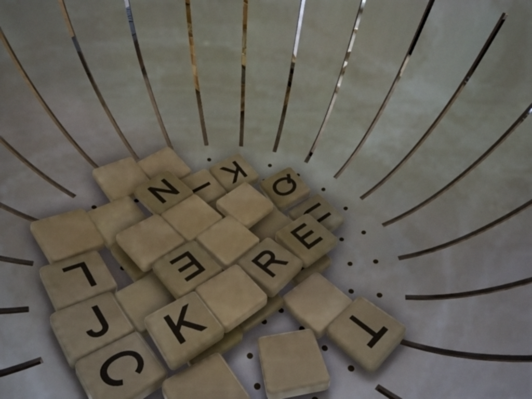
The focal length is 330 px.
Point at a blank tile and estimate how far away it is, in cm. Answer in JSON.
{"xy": [300, 353], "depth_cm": 10.1}
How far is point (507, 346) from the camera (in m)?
0.088
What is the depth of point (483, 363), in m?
0.089
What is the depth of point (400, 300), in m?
0.117
